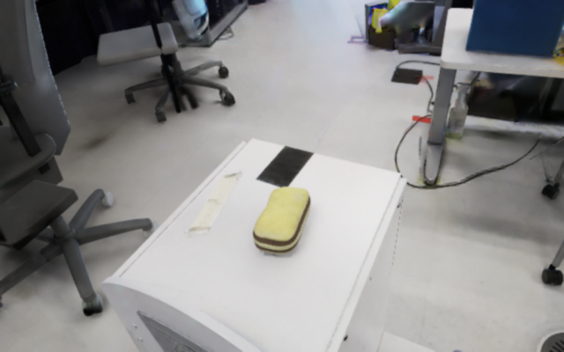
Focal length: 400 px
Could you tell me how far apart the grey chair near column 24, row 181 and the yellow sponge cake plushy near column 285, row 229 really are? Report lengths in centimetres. About 107.5 centimeters apart.
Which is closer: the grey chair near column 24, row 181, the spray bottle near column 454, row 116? That would be the grey chair.
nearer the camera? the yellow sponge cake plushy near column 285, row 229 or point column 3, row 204 The yellow sponge cake plushy near column 285, row 229 sits closer.
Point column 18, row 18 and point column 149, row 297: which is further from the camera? Farther: point column 18, row 18
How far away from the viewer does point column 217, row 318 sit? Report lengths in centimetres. That's 39.4 centimeters.
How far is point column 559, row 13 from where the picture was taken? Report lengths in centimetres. Roughly 126.0 centimeters.
